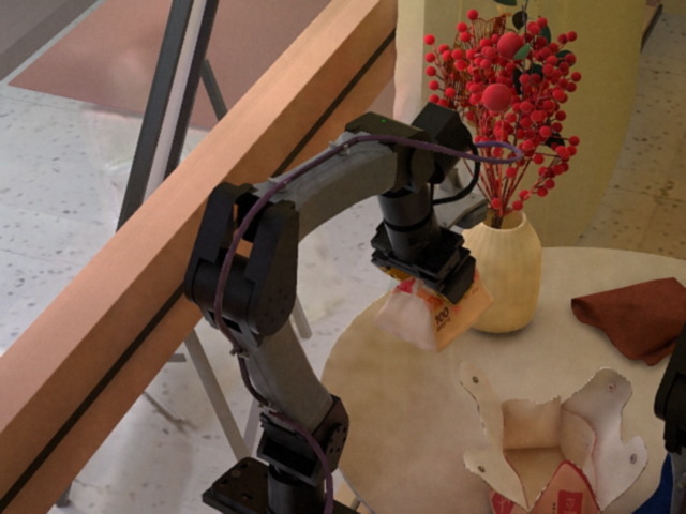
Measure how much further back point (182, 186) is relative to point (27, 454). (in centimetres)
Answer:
Point (182, 186) sits deeper in the scene than point (27, 454), by 30cm.
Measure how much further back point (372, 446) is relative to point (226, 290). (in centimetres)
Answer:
Point (372, 446) sits deeper in the scene than point (226, 290), by 40cm.
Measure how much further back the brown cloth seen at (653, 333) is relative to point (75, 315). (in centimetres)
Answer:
The brown cloth seen at (653, 333) sits deeper in the scene than point (75, 315), by 45cm.
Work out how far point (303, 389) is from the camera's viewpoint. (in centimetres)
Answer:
Point (303, 389) appears at a camera distance of 179cm.
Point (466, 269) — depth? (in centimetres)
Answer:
Point (466, 269) is at a depth of 193cm.
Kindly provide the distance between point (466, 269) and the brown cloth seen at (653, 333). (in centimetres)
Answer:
Measured point to point, point (466, 269) and the brown cloth seen at (653, 333) are 37cm apart.
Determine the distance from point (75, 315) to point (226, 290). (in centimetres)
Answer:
The distance separating point (75, 315) and point (226, 290) is roughly 19cm.
